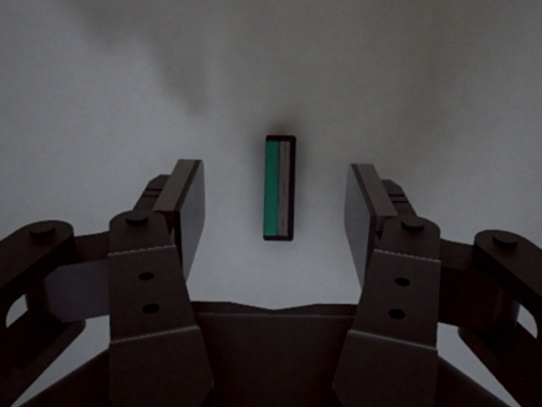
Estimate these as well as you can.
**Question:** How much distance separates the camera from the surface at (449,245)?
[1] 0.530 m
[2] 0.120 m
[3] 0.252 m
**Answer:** [2]

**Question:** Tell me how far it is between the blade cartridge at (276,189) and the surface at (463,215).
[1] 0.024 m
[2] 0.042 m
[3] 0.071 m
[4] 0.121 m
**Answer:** [3]

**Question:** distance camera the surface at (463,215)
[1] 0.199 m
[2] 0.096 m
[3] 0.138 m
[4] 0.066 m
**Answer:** [1]

